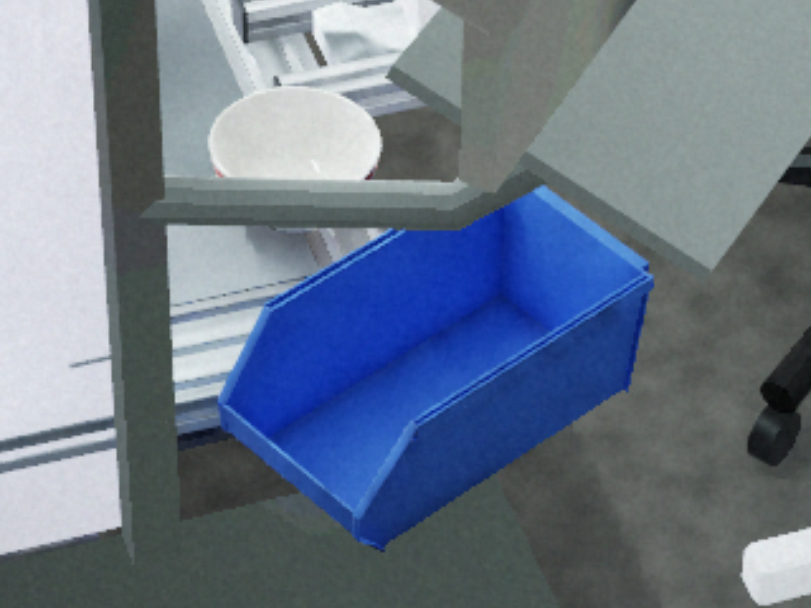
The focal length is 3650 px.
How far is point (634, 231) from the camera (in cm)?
198.4
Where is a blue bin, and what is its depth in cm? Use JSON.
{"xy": [391, 411], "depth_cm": 233.7}
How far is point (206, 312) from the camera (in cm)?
240.7
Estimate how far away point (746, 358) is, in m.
3.48
